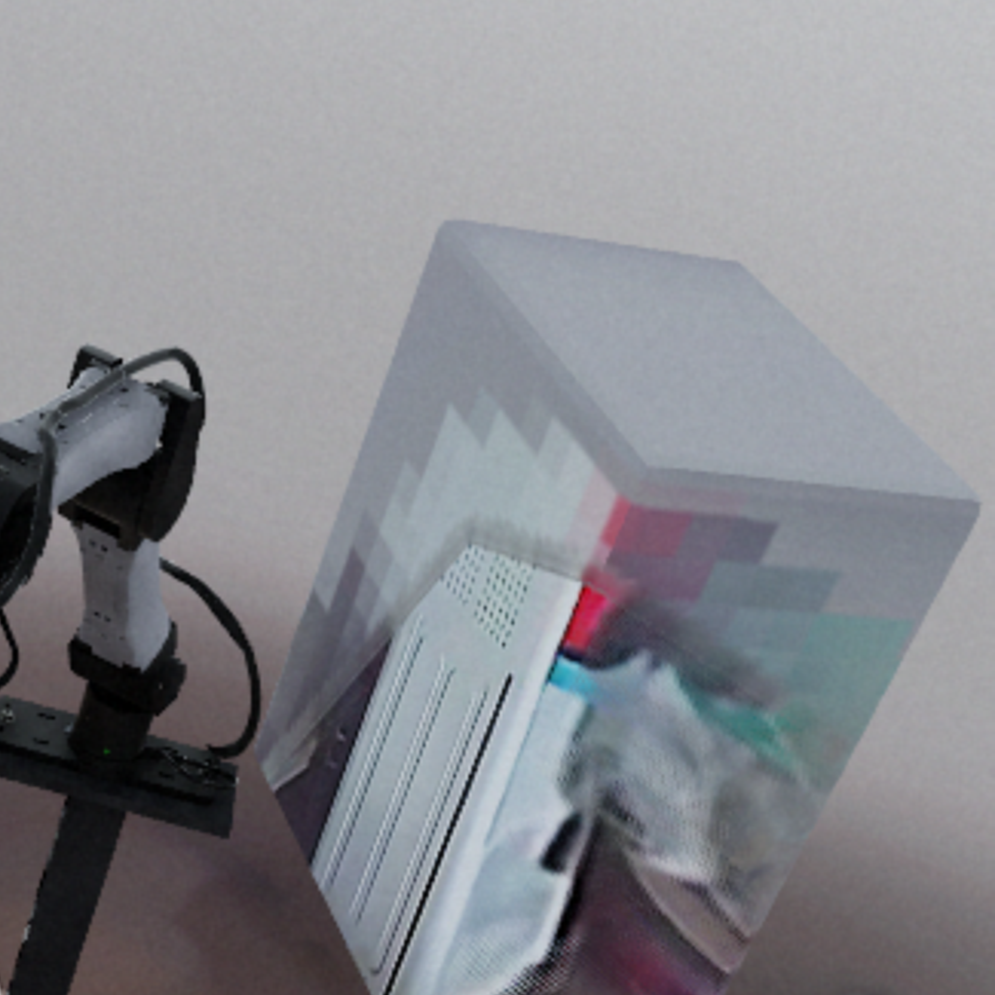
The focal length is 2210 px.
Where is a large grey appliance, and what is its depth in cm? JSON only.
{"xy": [555, 638], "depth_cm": 246.5}
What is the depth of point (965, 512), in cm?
249.6
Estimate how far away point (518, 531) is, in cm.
255.3
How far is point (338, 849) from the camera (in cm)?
293.9
